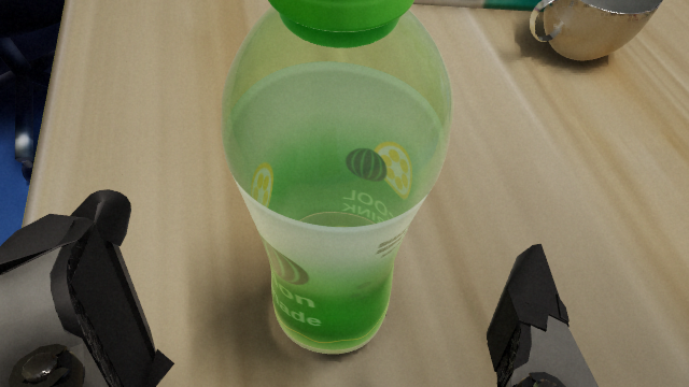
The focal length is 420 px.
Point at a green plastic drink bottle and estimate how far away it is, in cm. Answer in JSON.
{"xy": [324, 151], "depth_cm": 9.2}
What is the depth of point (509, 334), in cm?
10.3
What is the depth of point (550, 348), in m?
0.093
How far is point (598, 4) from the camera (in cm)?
38.2
